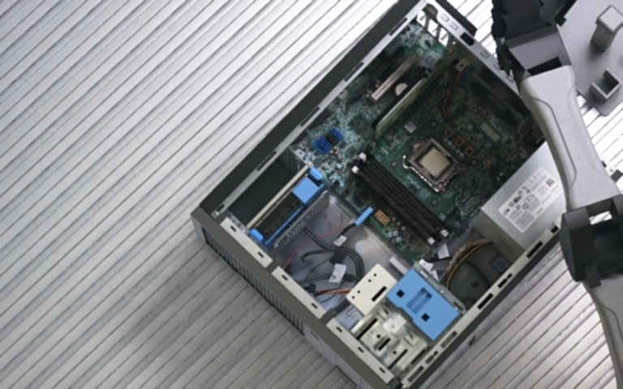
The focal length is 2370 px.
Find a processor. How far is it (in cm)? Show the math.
Position in the image: (427, 160)
Endpoints: (423, 152), (443, 171)
Size in the image = sqrt((443 - 423)**2 + (171 - 152)**2) = 28 px
Real size ~ 3.7 cm
Distance = focal length * real size / size in the image = 2370 * 3.7 / 28 = 313.2 cm
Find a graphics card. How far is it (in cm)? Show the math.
Position in the image: (392, 115)
Endpoints: (372, 132), (458, 45)
Size in the image = sqrt((458 - 372)**2 + (132 - 45)**2) = 122 px
Real size ~ 16.2 cm
Distance = focal length * real size / size in the image = 2370 * 16.2 / 122 = 314.7 cm
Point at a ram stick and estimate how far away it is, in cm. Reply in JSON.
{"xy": [409, 220], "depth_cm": 313.6}
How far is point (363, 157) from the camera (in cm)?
315.8
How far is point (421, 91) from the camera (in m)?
3.171
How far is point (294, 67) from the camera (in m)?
3.230
